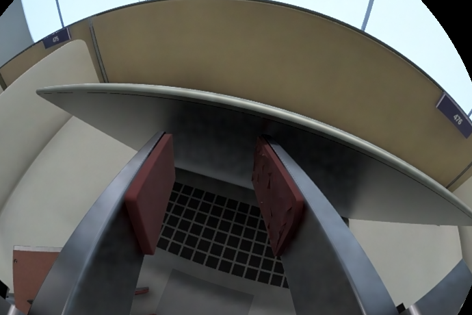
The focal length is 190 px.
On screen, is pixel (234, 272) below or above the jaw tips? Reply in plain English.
Pixel (234, 272) appears below the jaw tips in the image.
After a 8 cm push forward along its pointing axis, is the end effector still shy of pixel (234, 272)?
no
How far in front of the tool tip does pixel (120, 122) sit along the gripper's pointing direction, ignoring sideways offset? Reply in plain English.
5.3 cm ahead.
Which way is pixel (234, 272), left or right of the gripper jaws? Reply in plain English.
Right, as far as I can tell.
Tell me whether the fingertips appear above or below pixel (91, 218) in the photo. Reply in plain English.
In the photo, the fingertips are above pixel (91, 218).
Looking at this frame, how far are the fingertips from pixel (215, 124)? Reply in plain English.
The gap is 1.5 cm.
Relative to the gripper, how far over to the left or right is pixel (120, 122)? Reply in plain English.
Something like 6.7 cm left.
